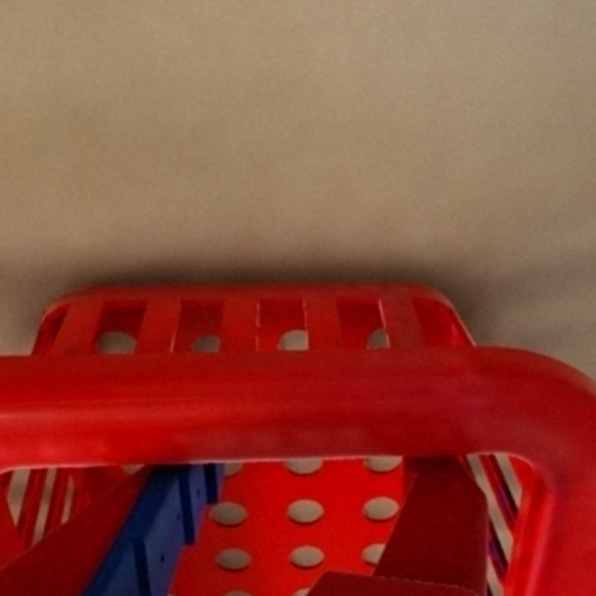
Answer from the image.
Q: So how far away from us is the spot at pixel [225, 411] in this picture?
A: about 12.3 centimetres
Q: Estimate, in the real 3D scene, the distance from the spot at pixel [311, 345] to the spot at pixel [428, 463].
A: about 3.9 centimetres
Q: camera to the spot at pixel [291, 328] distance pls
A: about 19.3 centimetres
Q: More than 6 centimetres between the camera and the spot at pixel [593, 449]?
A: yep
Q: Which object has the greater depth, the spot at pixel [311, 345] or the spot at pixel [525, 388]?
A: the spot at pixel [311, 345]
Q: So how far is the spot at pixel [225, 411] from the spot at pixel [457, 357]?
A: about 3.6 centimetres
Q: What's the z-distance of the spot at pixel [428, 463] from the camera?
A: about 13.2 centimetres
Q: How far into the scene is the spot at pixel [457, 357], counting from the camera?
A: about 12.7 centimetres
